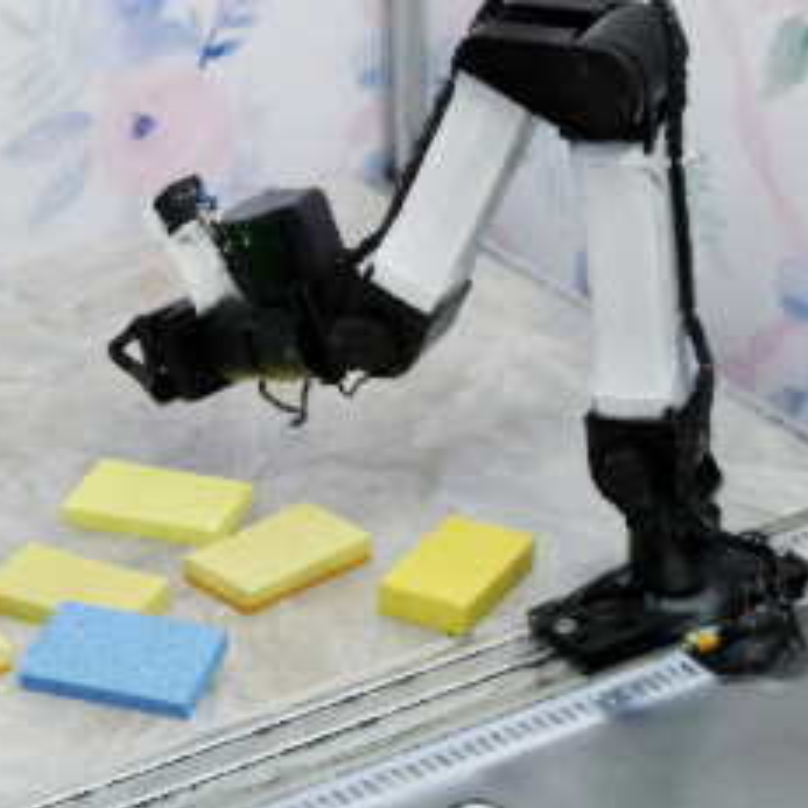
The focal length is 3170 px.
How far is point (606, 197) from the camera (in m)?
2.008
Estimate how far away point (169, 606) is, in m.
2.184
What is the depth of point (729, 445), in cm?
237.3
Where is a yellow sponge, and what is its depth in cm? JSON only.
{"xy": [239, 568], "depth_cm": 218.5}
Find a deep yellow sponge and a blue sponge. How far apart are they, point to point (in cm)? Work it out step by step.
Deep yellow sponge: at (463, 554), depth ≈ 218.7 cm
Blue sponge: at (64, 666), depth ≈ 208.7 cm
Gap in the image plane ≈ 27.8 cm
Depth gap = 218.7 − 208.7 = 10.0 cm
Straight-line distance = √(gap in the image plane² + depth gap²) = √(27.8² + 10.0²) = 29.5 cm
